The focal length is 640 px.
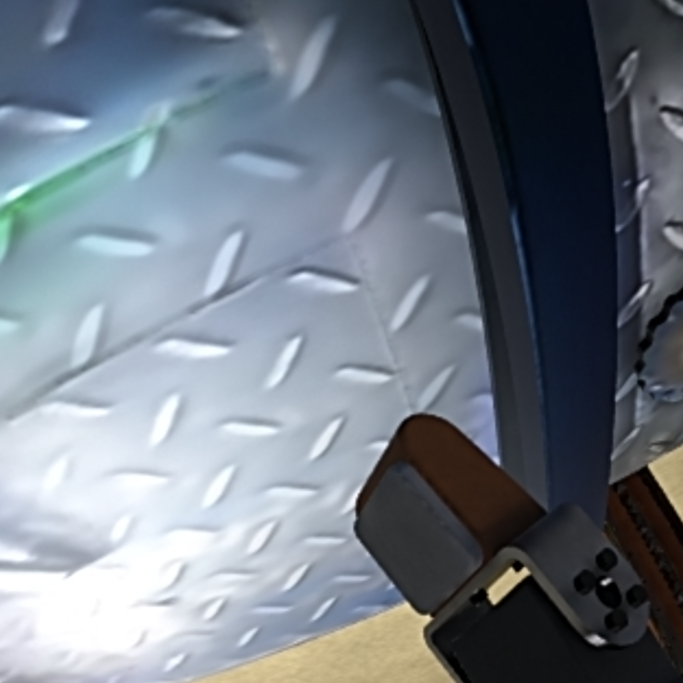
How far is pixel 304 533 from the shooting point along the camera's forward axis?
269mm

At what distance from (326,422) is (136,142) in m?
0.121

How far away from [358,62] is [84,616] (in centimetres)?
26.4

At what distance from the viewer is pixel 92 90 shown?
13.5cm

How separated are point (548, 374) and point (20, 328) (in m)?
0.163

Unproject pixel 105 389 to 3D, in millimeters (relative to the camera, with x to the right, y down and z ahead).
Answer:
(-73, 14, 190)

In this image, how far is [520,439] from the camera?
0.860 feet

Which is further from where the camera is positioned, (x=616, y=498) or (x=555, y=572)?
(x=616, y=498)

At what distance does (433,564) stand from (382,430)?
0.428 ft

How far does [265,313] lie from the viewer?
191mm

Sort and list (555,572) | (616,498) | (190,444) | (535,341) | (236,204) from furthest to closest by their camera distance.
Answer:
(616,498) → (190,444) → (535,341) → (236,204) → (555,572)

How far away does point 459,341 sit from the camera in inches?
8.74

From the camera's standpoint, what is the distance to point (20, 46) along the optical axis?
4.84 inches

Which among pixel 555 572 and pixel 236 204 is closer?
pixel 555 572

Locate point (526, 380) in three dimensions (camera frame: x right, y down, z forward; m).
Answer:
(0.064, 0.012, 0.217)

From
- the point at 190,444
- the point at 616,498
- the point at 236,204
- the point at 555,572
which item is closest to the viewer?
the point at 555,572

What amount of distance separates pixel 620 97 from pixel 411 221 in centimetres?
7.9

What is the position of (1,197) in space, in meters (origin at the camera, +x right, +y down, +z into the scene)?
(-0.083, -0.039, 0.143)

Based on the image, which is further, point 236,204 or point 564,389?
point 564,389

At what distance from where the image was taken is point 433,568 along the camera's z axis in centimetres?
11.0

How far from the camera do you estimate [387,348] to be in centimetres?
21.4

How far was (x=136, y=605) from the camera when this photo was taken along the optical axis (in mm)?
273
